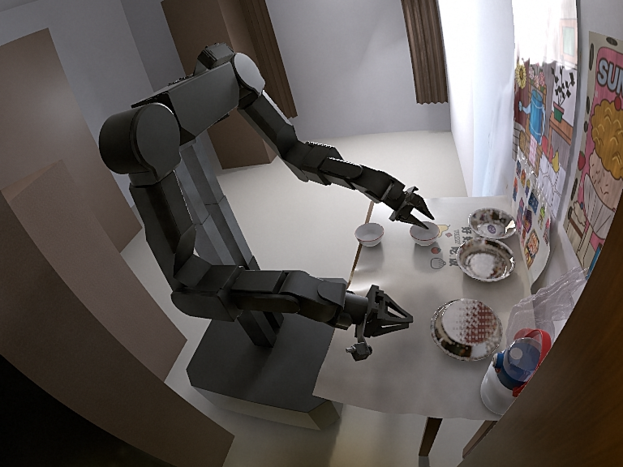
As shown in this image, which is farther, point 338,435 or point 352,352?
point 338,435

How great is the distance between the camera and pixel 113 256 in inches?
45.82

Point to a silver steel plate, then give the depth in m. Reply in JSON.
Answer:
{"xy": [485, 268], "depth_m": 0.732}

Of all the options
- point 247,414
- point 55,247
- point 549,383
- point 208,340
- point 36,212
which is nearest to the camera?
point 549,383

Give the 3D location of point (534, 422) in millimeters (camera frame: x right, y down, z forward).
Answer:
(240, 204, 243)

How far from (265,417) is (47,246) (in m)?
1.047

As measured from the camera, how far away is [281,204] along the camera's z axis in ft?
7.978

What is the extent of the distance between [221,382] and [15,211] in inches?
38.05

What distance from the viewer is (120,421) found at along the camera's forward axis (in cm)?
62.7

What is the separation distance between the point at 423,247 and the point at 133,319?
4.020 ft

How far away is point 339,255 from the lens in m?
1.826

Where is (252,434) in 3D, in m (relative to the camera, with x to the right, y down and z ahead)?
(-0.237, 0.813, 1.096)

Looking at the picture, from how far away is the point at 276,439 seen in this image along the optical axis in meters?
1.067

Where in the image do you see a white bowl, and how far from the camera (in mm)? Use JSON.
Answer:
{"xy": [365, 234], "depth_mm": 950}

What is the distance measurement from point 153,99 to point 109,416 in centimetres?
75.1

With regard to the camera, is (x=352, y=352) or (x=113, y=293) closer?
(x=352, y=352)

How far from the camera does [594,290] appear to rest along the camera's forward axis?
0.557 feet

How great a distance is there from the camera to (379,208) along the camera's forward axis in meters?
1.047

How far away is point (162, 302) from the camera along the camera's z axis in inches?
73.04
